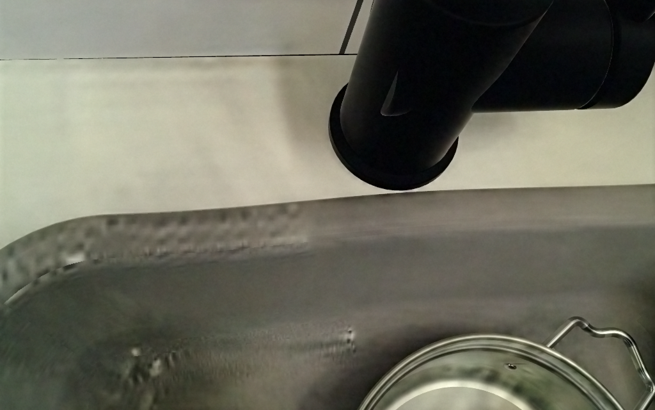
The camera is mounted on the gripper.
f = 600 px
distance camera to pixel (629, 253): 18.5 centimetres
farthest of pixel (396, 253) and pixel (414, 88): pixel (396, 253)
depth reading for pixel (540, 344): 18.8 centimetres
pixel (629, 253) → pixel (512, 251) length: 4.2 centimetres
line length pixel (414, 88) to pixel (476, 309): 11.2 centimetres
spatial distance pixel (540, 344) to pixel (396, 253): 6.2 centimetres
